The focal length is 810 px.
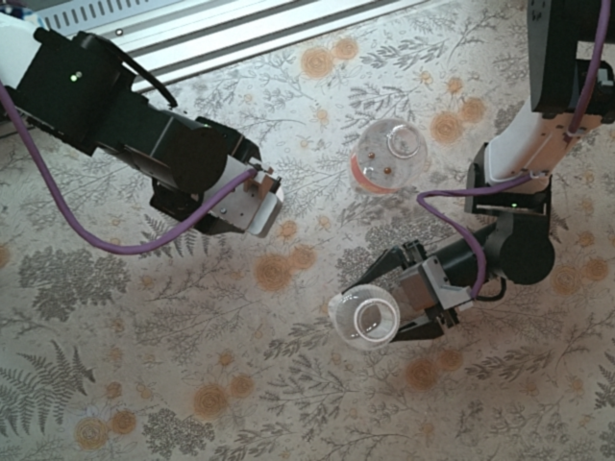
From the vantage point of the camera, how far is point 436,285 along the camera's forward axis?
0.809m

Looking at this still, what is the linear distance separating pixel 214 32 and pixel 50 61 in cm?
39.5

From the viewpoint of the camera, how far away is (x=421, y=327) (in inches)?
34.21

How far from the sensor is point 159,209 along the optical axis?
0.782 meters

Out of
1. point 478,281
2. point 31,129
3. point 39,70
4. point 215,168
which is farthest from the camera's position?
point 31,129

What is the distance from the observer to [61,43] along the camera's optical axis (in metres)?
0.627

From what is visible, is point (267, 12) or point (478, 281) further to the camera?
point (267, 12)

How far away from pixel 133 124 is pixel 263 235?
16.6 centimetres

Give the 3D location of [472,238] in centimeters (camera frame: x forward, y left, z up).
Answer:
(78.4, -16.0, -0.8)

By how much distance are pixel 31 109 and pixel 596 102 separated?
18.31 inches

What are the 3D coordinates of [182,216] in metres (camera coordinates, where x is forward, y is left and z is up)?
(0.762, 0.118, 0.013)

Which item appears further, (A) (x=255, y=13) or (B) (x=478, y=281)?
(A) (x=255, y=13)

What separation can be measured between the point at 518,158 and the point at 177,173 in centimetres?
34.0

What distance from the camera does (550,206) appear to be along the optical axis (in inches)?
34.73

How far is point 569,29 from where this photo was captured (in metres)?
0.656

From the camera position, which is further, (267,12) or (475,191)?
(267,12)

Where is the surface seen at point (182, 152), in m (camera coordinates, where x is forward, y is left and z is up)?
(0.638, 0.099, 0.062)

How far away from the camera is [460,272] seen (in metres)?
0.872

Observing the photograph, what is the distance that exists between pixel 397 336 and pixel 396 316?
3.49 inches

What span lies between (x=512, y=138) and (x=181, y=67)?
1.380 ft

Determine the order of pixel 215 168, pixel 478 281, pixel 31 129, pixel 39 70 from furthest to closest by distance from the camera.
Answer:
pixel 31 129 > pixel 478 281 > pixel 215 168 > pixel 39 70

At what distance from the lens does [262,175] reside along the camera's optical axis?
0.707 m

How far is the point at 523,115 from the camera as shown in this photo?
30.24 inches
